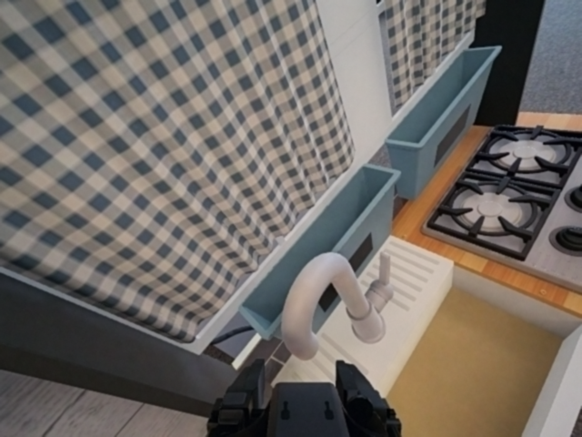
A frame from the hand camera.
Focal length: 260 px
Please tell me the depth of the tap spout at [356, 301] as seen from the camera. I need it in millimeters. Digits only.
302
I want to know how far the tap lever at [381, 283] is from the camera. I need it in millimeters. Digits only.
368
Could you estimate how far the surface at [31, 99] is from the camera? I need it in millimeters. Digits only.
129
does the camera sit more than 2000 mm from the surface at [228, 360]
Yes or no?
no
